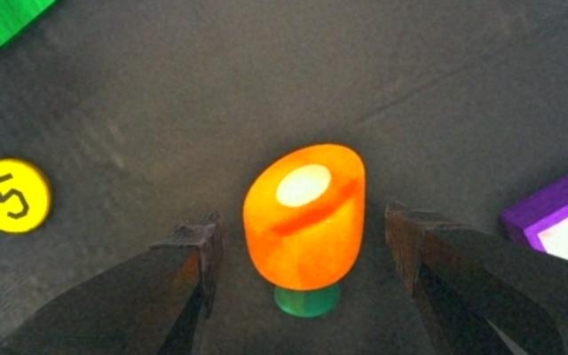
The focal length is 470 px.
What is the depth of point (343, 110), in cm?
15.3
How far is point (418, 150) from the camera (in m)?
0.155
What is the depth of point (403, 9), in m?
0.147
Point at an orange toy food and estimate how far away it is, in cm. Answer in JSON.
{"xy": [303, 237], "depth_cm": 12.4}
